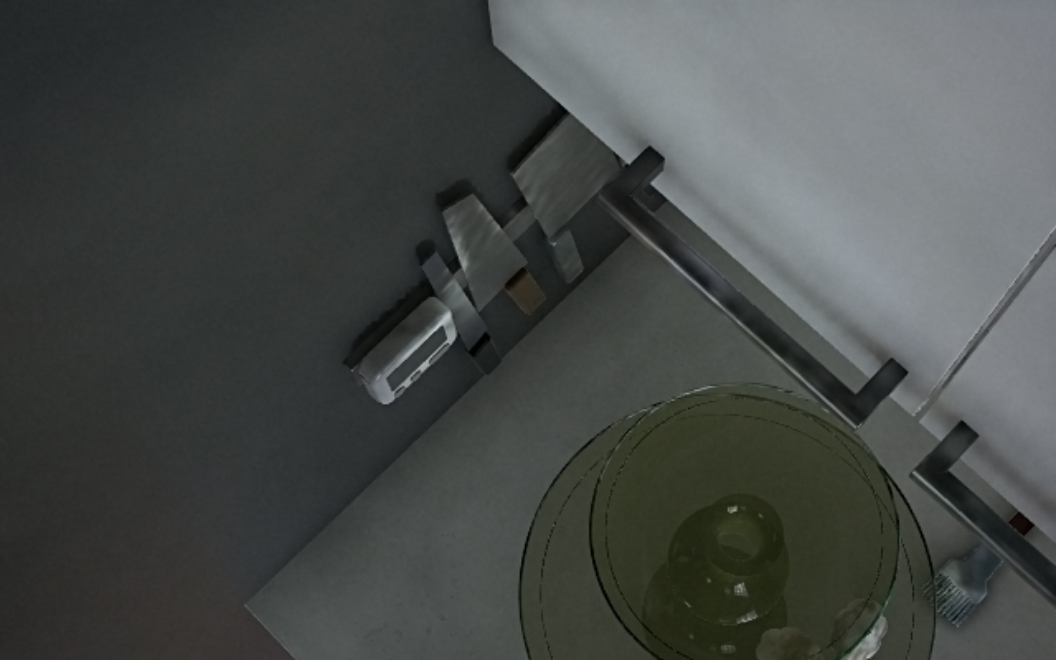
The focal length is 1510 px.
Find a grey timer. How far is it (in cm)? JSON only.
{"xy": [413, 335], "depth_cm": 99.8}
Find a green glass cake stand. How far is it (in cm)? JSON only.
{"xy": [690, 484], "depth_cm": 102.2}
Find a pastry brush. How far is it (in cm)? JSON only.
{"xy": [971, 586], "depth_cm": 120.7}
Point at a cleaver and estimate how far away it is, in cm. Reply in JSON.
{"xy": [550, 192], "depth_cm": 104.7}
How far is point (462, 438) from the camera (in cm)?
127.3
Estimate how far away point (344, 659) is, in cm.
121.9
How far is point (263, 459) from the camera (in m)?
1.026
